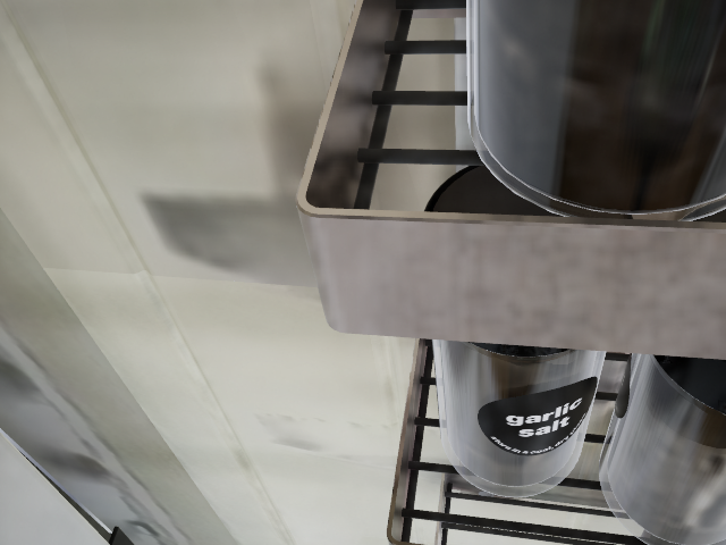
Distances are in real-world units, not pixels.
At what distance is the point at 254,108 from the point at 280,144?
0.042 ft

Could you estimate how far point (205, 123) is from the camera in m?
0.19

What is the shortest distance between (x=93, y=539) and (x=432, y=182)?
188 millimetres

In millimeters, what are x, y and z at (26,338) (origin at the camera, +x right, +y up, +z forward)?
(-140, -28, 308)

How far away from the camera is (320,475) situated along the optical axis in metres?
0.37

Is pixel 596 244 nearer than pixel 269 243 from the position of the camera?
Yes

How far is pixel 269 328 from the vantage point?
0.883 ft

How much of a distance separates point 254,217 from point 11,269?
10.7cm

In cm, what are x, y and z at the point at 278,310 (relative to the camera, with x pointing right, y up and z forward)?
(-3.0, -1.3, 25.8)

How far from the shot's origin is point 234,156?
20.1 centimetres

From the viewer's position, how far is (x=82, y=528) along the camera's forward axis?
26.6cm

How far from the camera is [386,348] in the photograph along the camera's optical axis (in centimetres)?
27.0

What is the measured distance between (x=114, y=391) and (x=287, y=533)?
0.18 m

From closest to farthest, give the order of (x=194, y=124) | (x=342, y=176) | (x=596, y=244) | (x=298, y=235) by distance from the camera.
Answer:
(x=596, y=244), (x=342, y=176), (x=194, y=124), (x=298, y=235)

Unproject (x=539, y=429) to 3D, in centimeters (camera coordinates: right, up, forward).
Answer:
(4.1, -3.6, 17.1)

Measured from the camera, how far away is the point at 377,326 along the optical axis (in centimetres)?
10.2

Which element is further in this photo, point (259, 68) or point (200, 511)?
point (200, 511)

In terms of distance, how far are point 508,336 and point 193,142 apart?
128 mm

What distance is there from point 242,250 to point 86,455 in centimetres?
23.5

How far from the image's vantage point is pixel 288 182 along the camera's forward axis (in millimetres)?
206

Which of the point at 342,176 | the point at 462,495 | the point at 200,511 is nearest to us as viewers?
the point at 342,176

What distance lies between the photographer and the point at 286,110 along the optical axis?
0.607 ft
